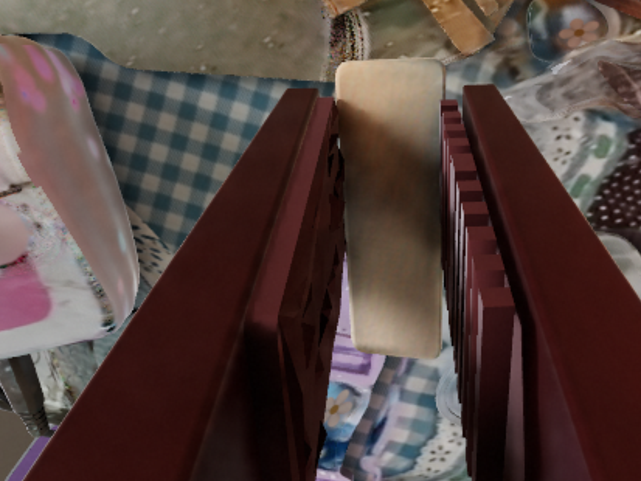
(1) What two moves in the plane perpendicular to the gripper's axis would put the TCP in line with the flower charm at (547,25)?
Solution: 2.8 inches to the right and 1.2 inches down
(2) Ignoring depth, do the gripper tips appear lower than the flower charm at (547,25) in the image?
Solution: yes
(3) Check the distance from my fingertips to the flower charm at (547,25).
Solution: approx. 9.2 inches
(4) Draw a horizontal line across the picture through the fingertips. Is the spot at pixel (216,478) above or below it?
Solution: below
